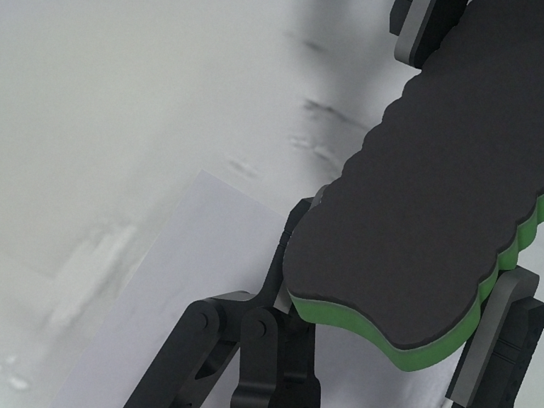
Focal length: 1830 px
Input: distance camera pixel (452, 61)
In cm, please. Number only.
Output: 51.9
Input: distance camera pixel (392, 200)
In cm, please. Number only.
Output: 49.3
Input: distance camera pixel (355, 51)
In cm, please. Number only.
Output: 86.6
